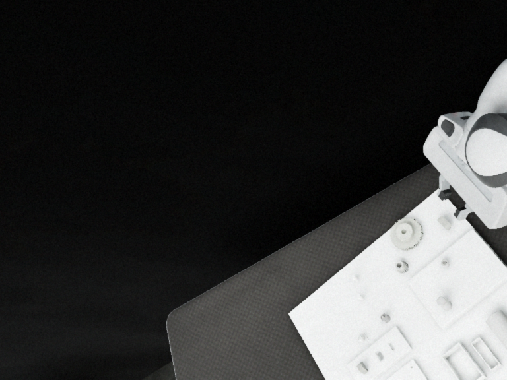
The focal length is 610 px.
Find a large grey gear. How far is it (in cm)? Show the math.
Position in the image: (402, 233)
Endpoints: (399, 219), (414, 248)
Apparent size = sqrt((414 - 399)**2 + (248 - 219)**2) = 33 px
True size ~ 6.3 cm
Distance = focal length * true size / apparent size = 610 * 6.3 / 33 = 116.5 cm
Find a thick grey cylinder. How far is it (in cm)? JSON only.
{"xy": [500, 318], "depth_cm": 98.1}
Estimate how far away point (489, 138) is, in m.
0.79
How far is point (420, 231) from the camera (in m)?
1.13
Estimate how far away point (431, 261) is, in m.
1.11
